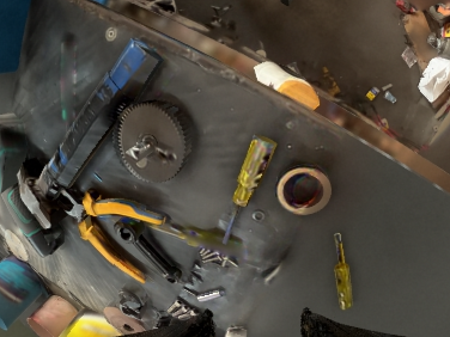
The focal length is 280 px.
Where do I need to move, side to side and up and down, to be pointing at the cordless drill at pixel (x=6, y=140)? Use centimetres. Left 31 centimeters and up 9 centimeters.
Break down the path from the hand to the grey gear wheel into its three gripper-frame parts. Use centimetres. Left 8 centimeters, up 9 centimeters and forward 12 centimeters.
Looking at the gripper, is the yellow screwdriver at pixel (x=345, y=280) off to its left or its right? Right.
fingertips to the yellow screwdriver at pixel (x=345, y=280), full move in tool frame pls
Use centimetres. Right 9 centimeters, down 5 centimeters and forward 15 centimeters.
